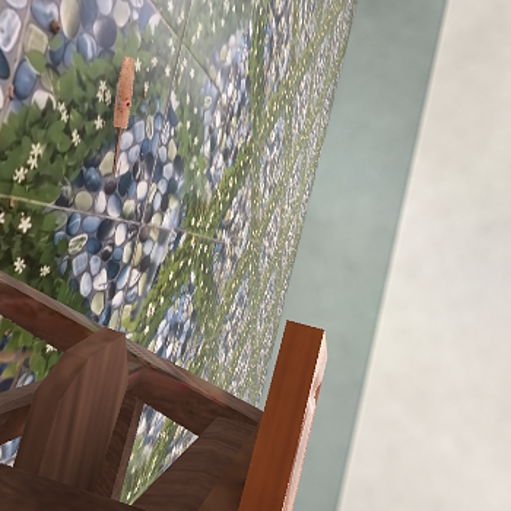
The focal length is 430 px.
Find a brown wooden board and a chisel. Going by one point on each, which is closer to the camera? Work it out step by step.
Brown wooden board: pixel (275, 481), depth ≈ 20.6 cm
Chisel: pixel (127, 83), depth ≈ 71.5 cm
Depths: 20.6 < 71.5
Closer: brown wooden board
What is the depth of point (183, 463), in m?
0.273
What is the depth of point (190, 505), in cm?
22.2
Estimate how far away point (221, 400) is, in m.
0.369
